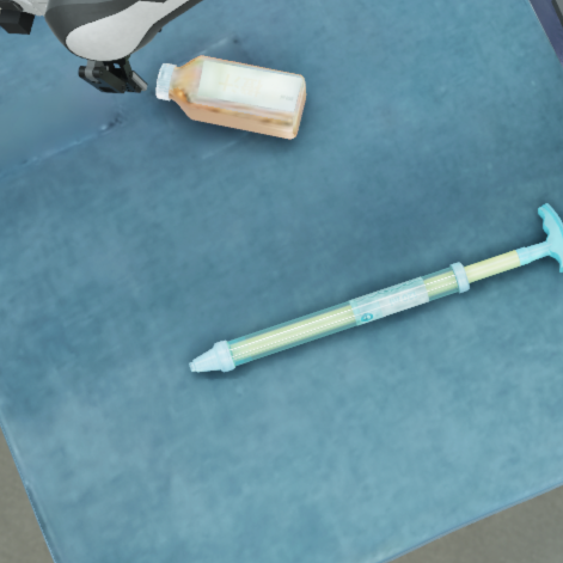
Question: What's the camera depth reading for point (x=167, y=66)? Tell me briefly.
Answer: Close to 2.42 m.

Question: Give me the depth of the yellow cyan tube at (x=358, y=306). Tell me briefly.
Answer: Looks like 2.35 m.

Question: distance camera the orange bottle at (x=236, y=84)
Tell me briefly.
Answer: 2.39 m from the camera.

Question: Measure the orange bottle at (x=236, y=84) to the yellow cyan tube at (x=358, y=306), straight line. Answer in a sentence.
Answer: I'd say 0.28 m.

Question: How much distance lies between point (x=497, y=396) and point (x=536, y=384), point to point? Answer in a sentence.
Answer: It comes to 0.04 m.

